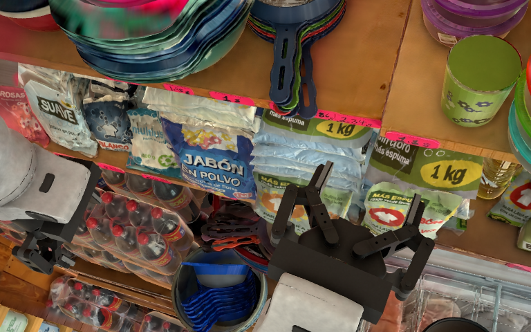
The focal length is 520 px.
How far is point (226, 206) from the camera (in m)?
1.25
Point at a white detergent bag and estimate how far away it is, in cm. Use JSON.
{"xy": [53, 122], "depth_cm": 109.0}
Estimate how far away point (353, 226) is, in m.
0.49
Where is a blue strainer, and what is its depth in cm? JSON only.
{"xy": [286, 19], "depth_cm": 69.2}
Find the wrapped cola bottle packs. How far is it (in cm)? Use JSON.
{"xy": [123, 232], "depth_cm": 127.1}
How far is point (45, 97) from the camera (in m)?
1.05
